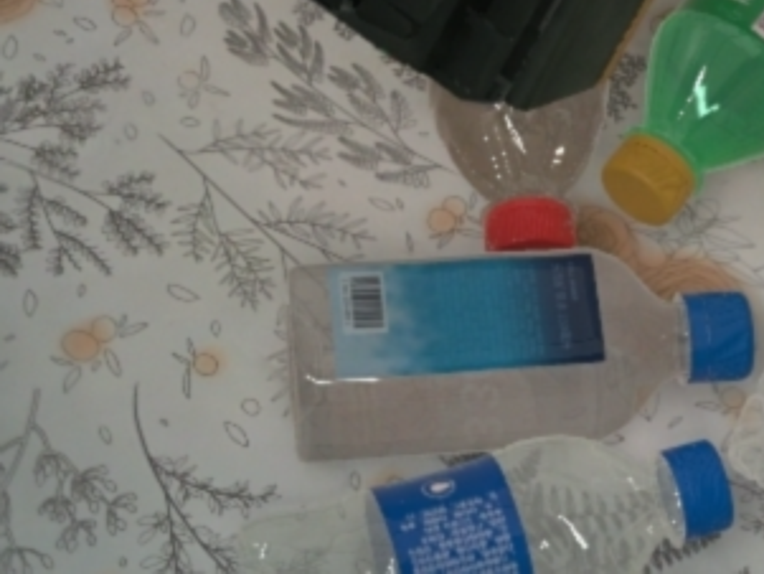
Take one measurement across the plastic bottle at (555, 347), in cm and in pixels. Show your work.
Actual size ≈ 13.9 cm
Endpoints: (287, 364), (707, 338)
Size in pixels = sqrt((707 - 287)^2 + (364 - 338)^2) = 421 px
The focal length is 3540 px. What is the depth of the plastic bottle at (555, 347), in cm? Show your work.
Distance = focal length * actual size / size in pixels = 3540 * 13.9 / 421 = 116.9 cm
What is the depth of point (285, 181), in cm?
123.6
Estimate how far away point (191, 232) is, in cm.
122.2
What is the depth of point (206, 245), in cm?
121.9
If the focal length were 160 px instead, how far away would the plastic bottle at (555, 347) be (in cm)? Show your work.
Distance = focal length * actual size / size in pixels = 160 * 13.9 / 421 = 5.3 cm
